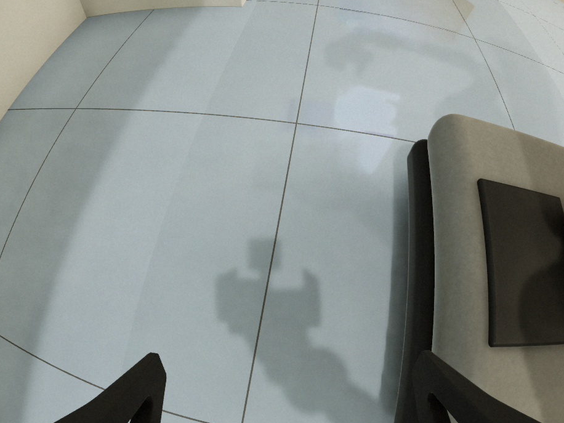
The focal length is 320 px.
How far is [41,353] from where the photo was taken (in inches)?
16.41

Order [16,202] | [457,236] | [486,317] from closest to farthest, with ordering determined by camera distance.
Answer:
[486,317] < [457,236] < [16,202]

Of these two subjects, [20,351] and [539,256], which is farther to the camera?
[20,351]

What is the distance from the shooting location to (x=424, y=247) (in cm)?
40.2

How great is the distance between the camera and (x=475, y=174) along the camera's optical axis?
1.138 feet

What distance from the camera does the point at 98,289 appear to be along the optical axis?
47.8 cm

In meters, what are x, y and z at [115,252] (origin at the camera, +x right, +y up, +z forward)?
(-0.293, -0.074, 0.511)

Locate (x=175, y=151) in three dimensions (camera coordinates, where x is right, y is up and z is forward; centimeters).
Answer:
(-21.3, 12.0, 61.2)

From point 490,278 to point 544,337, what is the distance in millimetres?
100

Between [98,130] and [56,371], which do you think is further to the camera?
[98,130]

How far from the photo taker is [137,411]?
3.26 inches

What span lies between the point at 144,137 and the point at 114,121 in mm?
110

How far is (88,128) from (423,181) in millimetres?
718

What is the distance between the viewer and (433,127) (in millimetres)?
424

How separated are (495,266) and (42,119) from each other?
1004mm

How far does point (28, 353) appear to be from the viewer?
41.2cm

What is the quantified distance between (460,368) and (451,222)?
0.166 m

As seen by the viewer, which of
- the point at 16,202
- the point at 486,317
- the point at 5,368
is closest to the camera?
the point at 486,317

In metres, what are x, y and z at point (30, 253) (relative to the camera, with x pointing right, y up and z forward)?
(-0.504, -0.088, 0.502)

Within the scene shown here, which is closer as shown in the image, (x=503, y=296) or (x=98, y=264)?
(x=503, y=296)

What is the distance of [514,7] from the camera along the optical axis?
1.092 meters

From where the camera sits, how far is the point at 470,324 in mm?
271

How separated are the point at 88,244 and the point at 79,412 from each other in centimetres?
55.1
